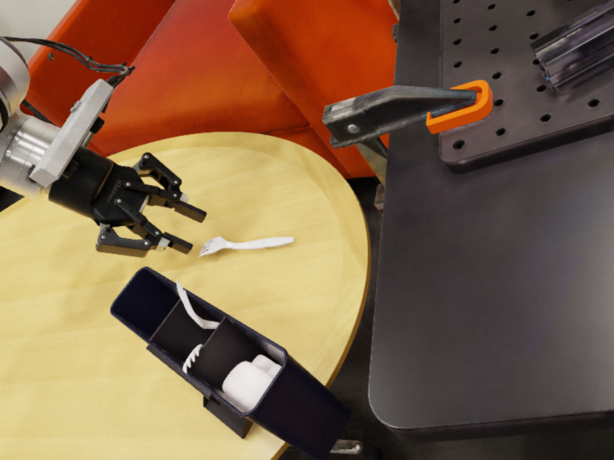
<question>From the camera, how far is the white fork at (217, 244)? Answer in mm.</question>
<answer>That's 792 mm.</answer>
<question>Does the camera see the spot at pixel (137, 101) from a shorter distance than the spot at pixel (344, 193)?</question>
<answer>no</answer>
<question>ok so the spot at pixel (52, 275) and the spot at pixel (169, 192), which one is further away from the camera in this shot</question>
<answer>The spot at pixel (52, 275), it's more distant.</answer>
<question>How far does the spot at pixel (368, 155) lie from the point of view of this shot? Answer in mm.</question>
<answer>Approximately 426 mm.</answer>
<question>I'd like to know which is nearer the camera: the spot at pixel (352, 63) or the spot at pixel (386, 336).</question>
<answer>Should be the spot at pixel (386, 336).</answer>
